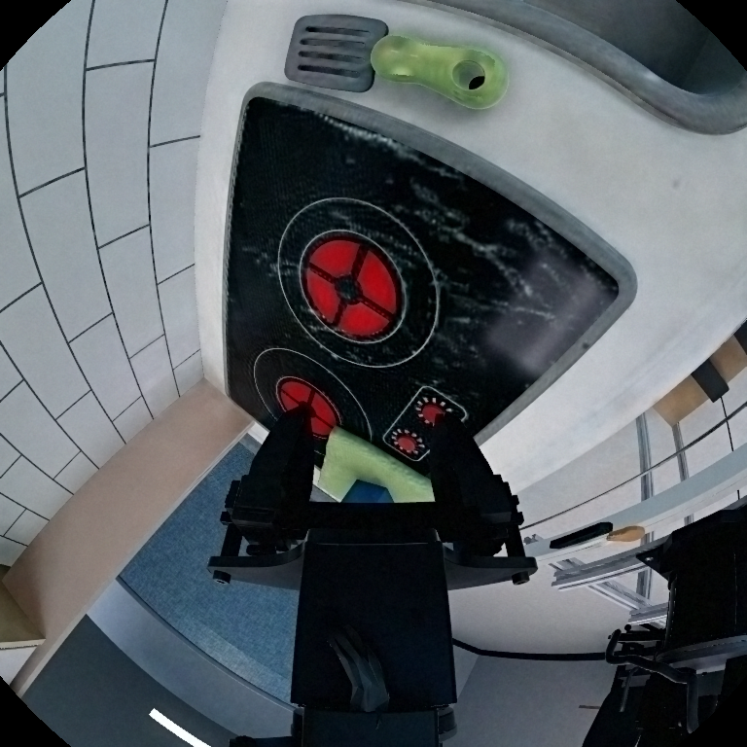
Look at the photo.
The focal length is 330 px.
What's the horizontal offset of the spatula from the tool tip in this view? Right 2.2 cm.
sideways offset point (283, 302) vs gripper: Left 5.2 cm.
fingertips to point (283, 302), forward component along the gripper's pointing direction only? About 7.9 cm.
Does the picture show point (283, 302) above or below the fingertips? Above.
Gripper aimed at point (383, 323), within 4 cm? Yes.
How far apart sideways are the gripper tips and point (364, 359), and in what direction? Left 0.5 cm.
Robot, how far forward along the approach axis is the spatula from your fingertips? About 1.4 cm.
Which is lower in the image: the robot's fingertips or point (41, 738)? Point (41, 738).
